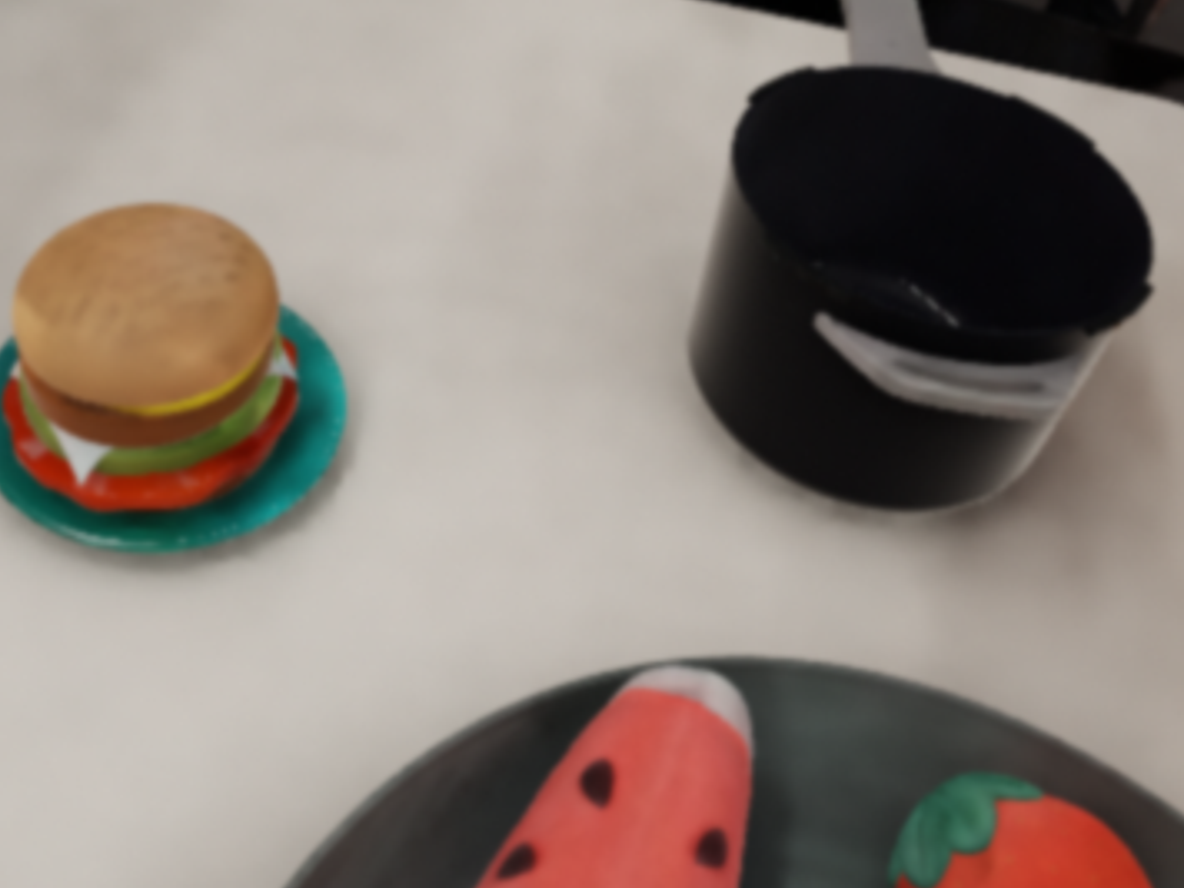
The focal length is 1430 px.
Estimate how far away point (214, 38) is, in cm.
54.1
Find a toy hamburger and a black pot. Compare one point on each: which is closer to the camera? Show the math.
Toy hamburger: pixel (181, 387), depth ≈ 34.2 cm
Black pot: pixel (853, 274), depth ≈ 47.4 cm
Comparison: 34.2 < 47.4
Closer: toy hamburger
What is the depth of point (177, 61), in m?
0.53
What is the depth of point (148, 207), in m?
0.37
